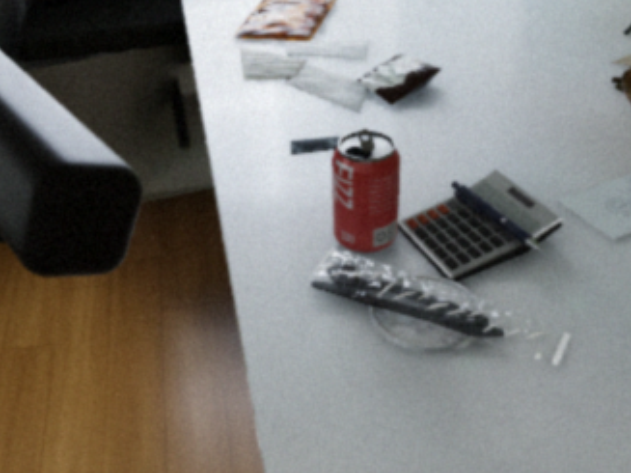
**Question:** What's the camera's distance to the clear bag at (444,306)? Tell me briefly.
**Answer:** Roughly 0.805 m from the viewpoint.

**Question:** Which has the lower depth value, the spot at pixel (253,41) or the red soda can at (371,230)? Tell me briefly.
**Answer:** Should be the red soda can at (371,230).

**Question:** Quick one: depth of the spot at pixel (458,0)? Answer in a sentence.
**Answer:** The spot at pixel (458,0) sits about 1.422 m away.

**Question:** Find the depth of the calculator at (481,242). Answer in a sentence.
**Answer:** Its depth is about 0.880 m.

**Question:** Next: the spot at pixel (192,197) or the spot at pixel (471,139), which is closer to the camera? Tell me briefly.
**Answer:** The spot at pixel (471,139), by the look of it.

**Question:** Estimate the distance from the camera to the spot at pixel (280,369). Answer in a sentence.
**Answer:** The depth is 0.761 m.

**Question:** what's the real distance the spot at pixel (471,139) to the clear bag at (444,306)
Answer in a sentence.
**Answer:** That's roughly 0.330 m.

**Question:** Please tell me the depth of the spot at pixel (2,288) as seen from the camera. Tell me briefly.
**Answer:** Looks like 1.979 m.

